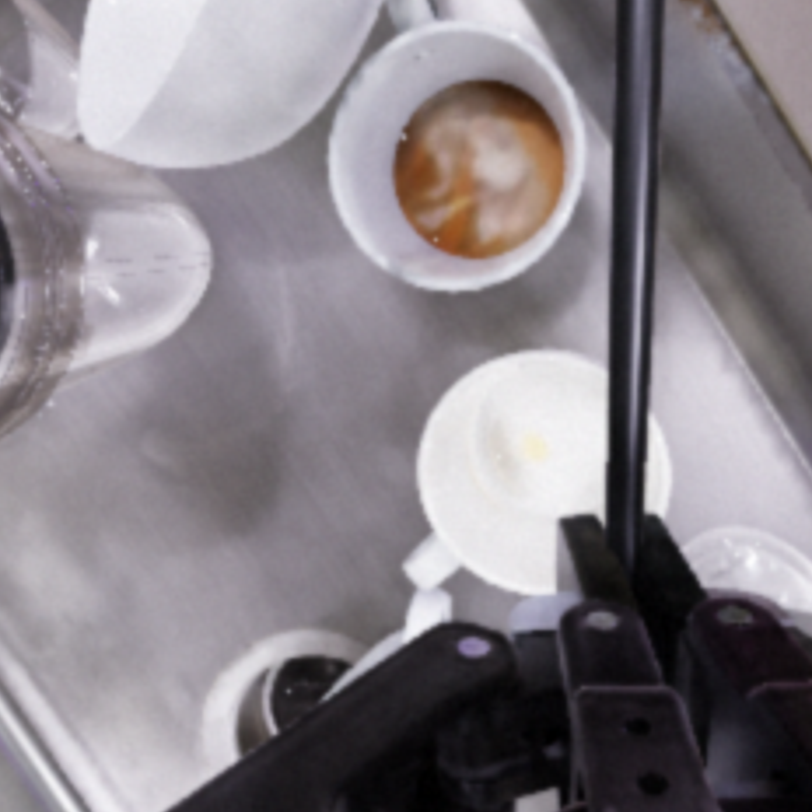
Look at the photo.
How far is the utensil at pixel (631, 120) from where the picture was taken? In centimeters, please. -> 13.3 cm from the camera.
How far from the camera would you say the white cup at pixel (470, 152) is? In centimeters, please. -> It's 35.7 cm away.
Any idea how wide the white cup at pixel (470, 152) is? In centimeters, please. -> Looks like 8.8 cm.
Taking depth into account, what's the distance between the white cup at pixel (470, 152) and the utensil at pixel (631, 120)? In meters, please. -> It's about 0.233 m.
